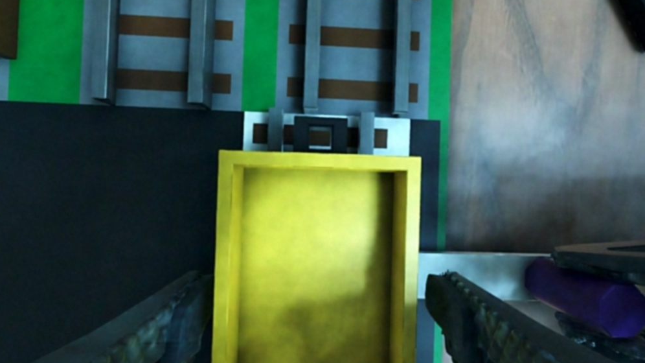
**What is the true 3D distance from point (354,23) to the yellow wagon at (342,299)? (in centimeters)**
11.7 cm

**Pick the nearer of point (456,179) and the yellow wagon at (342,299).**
The yellow wagon at (342,299)

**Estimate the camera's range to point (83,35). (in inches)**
4.8 in

